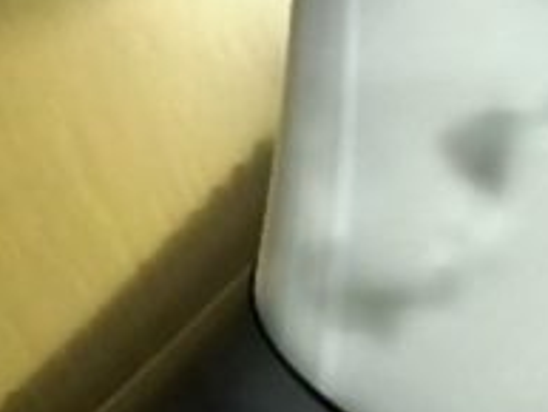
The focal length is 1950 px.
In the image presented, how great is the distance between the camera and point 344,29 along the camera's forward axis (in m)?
0.164

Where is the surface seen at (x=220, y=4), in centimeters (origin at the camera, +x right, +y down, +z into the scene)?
(-0.5, -1.9, 18.9)

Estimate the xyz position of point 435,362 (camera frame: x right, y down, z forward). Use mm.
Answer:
(15, 14, 178)

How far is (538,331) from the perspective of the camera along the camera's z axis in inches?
6.95

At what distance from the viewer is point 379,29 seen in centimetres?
16.4

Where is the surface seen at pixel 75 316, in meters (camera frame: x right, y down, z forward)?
(-0.021, 0.012, 0.208)

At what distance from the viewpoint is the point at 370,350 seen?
177 mm

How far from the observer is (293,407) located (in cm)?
17.8

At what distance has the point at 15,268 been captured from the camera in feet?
0.673

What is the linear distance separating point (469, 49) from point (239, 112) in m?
0.036

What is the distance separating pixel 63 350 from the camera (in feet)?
0.689

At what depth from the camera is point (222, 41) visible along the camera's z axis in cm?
19.1

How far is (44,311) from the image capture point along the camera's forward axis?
0.208 metres
